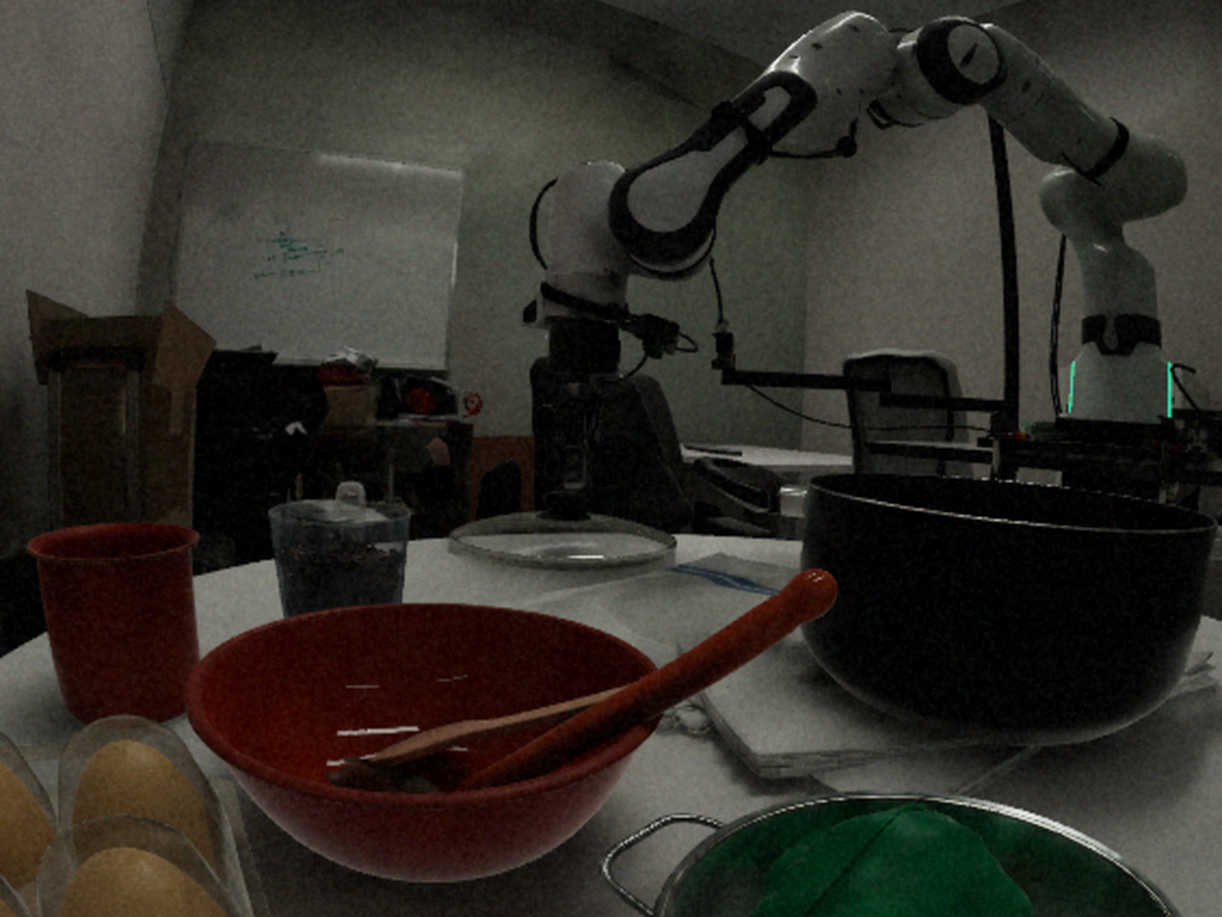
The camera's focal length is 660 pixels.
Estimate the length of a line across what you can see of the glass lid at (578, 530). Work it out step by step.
Real size ≈ 23.0 cm
Edge pixels: (452, 530), (663, 530)
Apparent size = 663 - 452 = 211 px
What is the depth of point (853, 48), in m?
0.570
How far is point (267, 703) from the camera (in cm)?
21.3
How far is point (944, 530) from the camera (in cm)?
24.0
